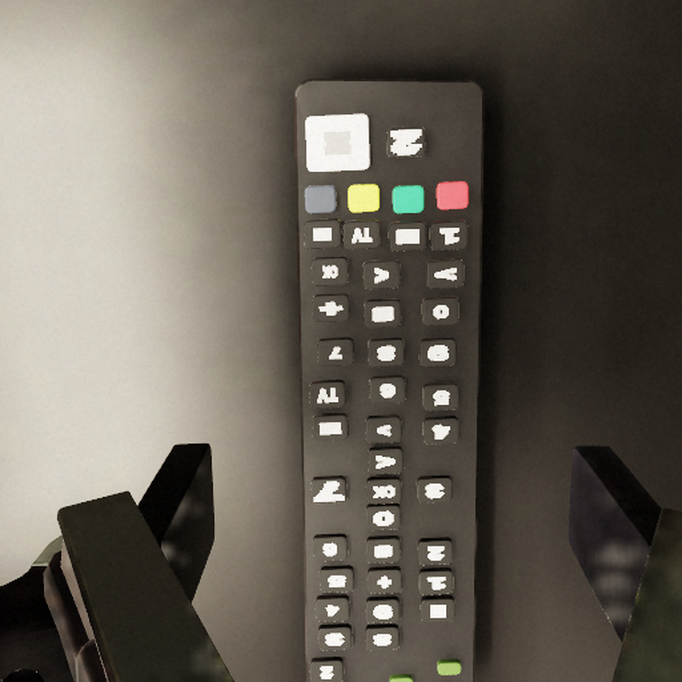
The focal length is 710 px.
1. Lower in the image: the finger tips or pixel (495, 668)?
pixel (495, 668)
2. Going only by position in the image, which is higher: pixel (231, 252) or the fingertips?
pixel (231, 252)
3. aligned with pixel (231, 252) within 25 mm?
no
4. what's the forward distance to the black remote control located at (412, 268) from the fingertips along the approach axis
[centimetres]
around 2.1 cm
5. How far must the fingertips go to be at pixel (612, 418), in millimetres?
around 72 mm
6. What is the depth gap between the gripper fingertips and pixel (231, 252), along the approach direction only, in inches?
around 1.5 in
